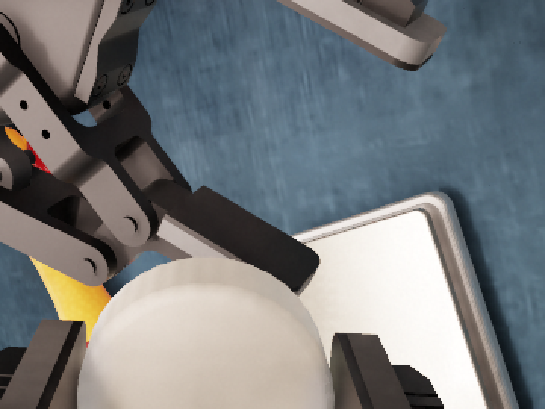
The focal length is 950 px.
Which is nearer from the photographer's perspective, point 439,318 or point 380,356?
point 380,356

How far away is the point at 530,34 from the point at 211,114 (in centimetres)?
14.7

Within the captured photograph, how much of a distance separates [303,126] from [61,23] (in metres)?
0.18

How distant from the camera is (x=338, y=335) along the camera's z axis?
0.494 feet

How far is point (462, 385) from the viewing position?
350 millimetres

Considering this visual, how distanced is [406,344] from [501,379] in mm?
36

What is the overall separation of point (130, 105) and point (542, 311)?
0.17 meters

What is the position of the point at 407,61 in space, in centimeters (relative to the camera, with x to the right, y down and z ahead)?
(2.8, -2.9, 19.9)

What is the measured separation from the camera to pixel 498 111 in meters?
0.34

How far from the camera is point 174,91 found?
0.43m

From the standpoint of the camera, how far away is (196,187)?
1.430ft

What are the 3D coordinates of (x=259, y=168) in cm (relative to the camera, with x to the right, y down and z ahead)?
(-0.6, -1.5, 41.2)

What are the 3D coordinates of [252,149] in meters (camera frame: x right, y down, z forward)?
(-0.009, -0.024, 0.413)

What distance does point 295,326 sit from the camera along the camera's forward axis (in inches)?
5.64

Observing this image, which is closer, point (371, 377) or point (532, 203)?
point (371, 377)

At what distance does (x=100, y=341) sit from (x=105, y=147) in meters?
0.10

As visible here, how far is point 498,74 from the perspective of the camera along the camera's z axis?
34.3 cm

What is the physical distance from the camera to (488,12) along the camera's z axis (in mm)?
342

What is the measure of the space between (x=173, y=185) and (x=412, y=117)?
143 mm

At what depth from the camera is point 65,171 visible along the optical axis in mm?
233
